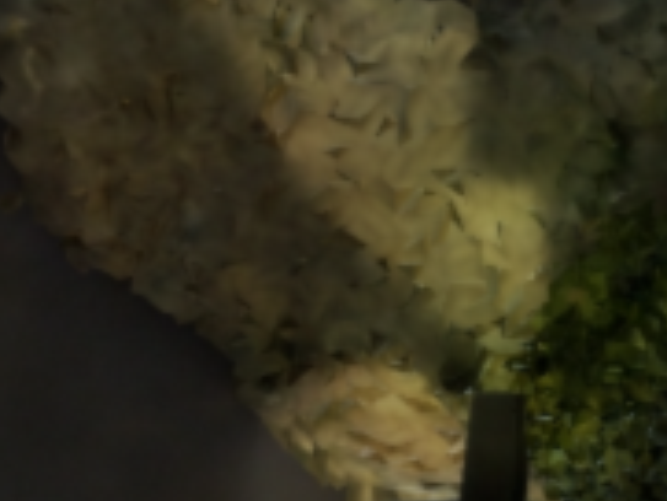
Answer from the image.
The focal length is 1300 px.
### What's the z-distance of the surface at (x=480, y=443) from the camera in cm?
By my estimate, the surface at (x=480, y=443) is 14.7 cm from the camera.

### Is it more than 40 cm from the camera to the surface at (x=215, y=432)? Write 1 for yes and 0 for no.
0

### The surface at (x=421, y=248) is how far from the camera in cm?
From the viewpoint of this photo, the surface at (x=421, y=248) is 18.7 cm away.

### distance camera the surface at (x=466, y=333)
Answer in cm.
The picture puts the surface at (x=466, y=333) at a depth of 19.1 cm.

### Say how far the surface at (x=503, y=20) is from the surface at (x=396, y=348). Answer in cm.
Taking depth into account, the surface at (x=503, y=20) and the surface at (x=396, y=348) are 5.1 cm apart.

